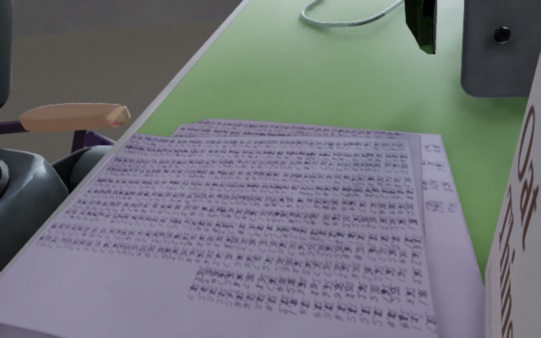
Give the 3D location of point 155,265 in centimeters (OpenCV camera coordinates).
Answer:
(-5.7, 4.7, 23.0)

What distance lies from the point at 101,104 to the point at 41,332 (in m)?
0.392

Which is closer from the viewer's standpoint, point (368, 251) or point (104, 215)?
point (368, 251)

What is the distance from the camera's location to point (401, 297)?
189 millimetres

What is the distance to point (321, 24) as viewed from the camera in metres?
0.430

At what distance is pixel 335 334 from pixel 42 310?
0.450ft

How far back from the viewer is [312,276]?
0.206 m

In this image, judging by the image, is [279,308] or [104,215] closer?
[279,308]

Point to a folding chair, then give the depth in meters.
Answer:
(51, 118), 0.554 meters

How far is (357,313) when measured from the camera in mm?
187

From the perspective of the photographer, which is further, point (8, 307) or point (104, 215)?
point (104, 215)

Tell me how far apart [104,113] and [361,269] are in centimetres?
41.8

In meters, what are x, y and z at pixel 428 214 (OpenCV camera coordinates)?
(0.076, 0.022, 0.226)

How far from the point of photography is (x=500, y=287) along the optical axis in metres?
0.151

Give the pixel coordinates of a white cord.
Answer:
(308,6)

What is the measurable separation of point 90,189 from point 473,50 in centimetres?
22.7

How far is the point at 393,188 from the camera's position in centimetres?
24.0

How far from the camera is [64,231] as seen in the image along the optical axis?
0.264 metres

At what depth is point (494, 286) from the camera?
0.162m
